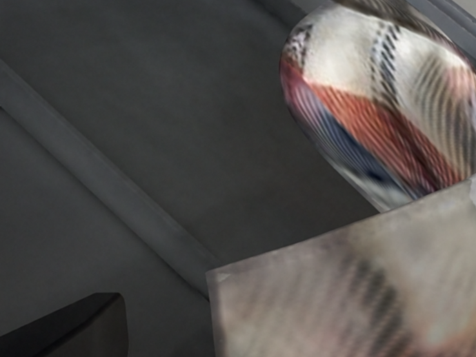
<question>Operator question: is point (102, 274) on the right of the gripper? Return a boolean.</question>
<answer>False</answer>
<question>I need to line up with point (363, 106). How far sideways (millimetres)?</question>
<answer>Left: 4 mm</answer>
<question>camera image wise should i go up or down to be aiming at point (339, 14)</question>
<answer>Up</answer>
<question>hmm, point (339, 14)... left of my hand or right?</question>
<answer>Left</answer>
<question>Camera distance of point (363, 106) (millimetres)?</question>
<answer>Approximately 242 mm</answer>
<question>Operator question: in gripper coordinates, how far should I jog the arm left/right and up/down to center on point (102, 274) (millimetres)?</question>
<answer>Left: 74 mm and down: 28 mm</answer>
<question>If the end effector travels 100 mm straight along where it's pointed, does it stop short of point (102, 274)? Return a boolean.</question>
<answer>False</answer>
